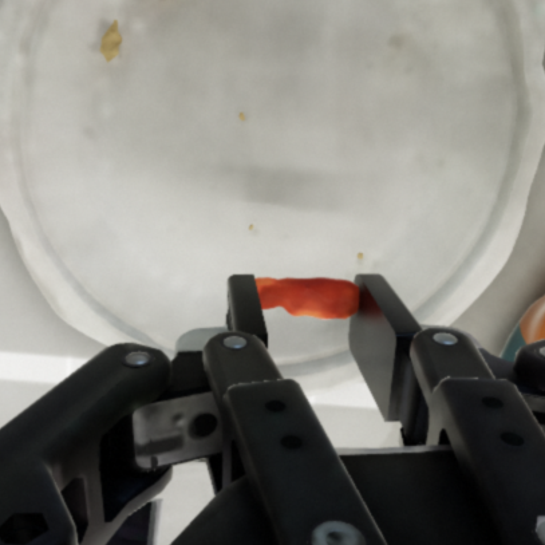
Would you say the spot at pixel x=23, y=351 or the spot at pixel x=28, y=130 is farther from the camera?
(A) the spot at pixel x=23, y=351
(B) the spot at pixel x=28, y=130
A
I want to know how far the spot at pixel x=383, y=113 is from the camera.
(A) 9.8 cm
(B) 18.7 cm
B
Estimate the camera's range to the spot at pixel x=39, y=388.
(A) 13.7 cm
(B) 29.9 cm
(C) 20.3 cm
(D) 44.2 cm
C
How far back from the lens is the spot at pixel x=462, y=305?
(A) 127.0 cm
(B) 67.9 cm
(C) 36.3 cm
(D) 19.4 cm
D
